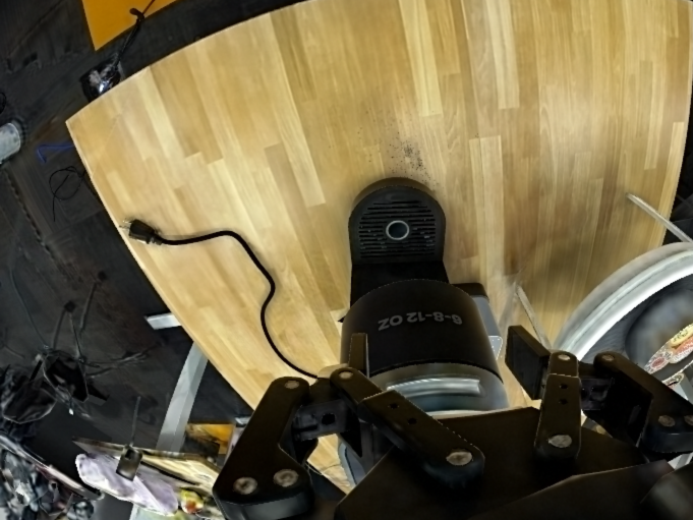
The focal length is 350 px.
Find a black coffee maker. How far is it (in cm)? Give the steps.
Location: (400, 231)
Edge pixels: (348, 222), (445, 217)
Apparent span = sqrt((445 - 348)^2 + (222 - 217)^2) = 97 px
Real span ≈ 11.9 cm
Distance from the camera = focal length * real span / apparent span = 350 * 11.9 / 97 = 42.9 cm
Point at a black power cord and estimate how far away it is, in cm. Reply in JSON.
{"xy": [140, 232], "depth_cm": 40.5}
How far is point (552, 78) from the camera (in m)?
0.34
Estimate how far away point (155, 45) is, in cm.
79.8
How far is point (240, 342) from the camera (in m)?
0.58
